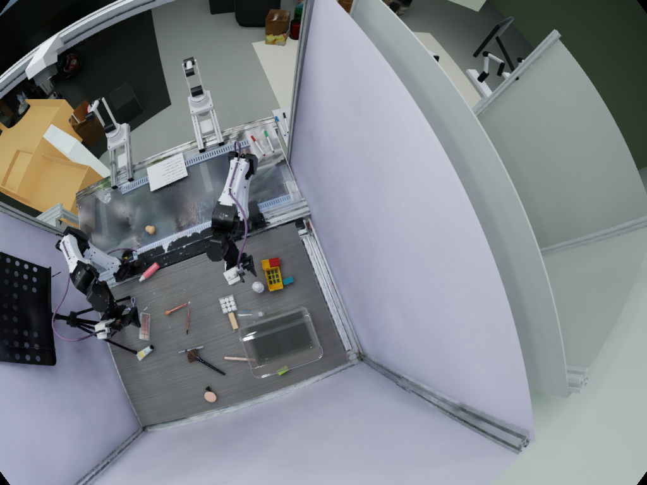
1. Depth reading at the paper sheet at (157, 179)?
Its depth is about 1.177 meters.
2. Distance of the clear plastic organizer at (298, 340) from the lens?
Its depth is about 0.853 meters.
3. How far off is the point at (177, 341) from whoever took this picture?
1.059 meters.
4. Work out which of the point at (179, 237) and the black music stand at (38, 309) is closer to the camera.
The black music stand at (38, 309) is nearer.
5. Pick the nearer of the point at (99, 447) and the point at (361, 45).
Closer: the point at (361, 45)
